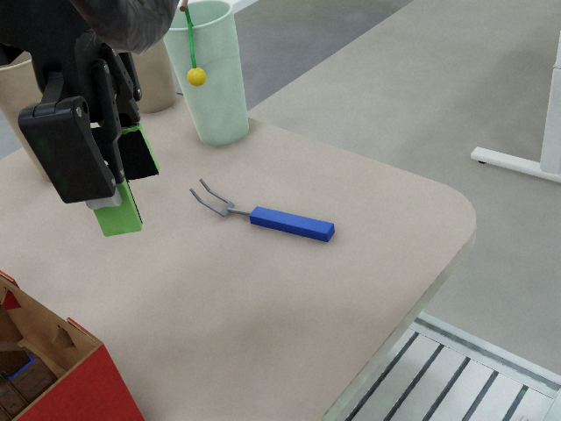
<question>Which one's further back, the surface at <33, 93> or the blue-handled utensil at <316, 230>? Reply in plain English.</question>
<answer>The surface at <33, 93> sits farther back.</answer>
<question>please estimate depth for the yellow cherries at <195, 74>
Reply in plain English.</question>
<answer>61.7 cm or so.</answer>
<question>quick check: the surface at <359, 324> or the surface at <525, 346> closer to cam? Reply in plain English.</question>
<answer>The nearer one is the surface at <359, 324>.</answer>
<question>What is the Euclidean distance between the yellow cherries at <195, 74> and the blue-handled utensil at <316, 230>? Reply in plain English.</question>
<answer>About 21.0 cm, straight-line.</answer>
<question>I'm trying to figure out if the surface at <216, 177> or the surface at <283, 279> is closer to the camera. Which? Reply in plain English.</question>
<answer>The surface at <283, 279>, by the look of it.</answer>
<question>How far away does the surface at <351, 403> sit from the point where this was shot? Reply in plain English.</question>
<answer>Looks like 59.9 cm.</answer>
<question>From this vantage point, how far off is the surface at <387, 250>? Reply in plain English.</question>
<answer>About 54.5 cm from the camera.</answer>
